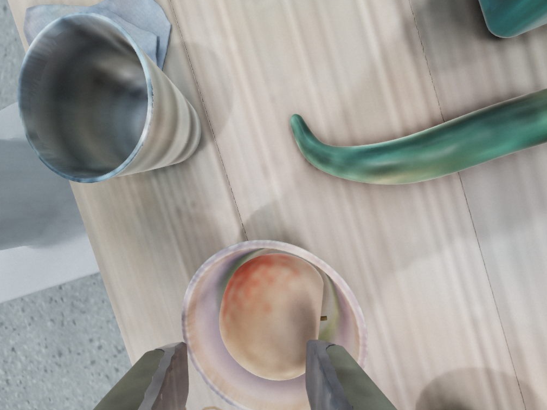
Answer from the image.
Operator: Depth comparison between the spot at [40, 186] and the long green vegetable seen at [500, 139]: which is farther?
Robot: The spot at [40, 186].
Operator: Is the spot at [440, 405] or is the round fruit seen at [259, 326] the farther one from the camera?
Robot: The spot at [440, 405].
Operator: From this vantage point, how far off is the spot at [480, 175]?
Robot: About 147 millimetres.
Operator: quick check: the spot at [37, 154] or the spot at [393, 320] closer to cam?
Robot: The spot at [37, 154].
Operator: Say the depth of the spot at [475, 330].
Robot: About 156 millimetres.
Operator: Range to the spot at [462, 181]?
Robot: About 149 millimetres.
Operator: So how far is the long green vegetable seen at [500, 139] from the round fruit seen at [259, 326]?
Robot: About 151 millimetres.
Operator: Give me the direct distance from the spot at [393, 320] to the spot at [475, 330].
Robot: About 50 millimetres.
